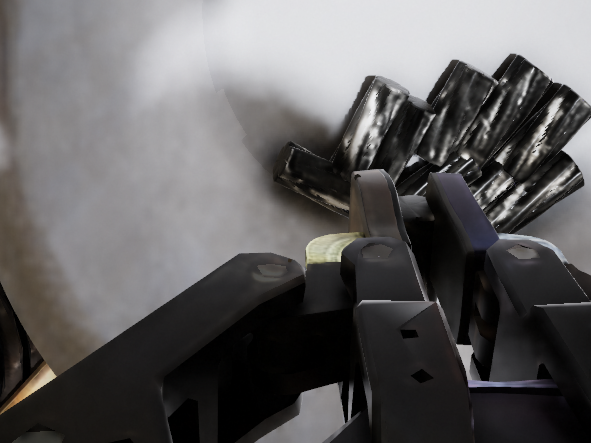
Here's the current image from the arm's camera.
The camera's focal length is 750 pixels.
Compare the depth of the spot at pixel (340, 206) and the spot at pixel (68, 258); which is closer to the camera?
the spot at pixel (68, 258)

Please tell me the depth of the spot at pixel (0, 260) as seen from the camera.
172 millimeters

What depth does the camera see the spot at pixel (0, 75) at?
153 millimeters

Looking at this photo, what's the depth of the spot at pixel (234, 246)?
257 millimeters

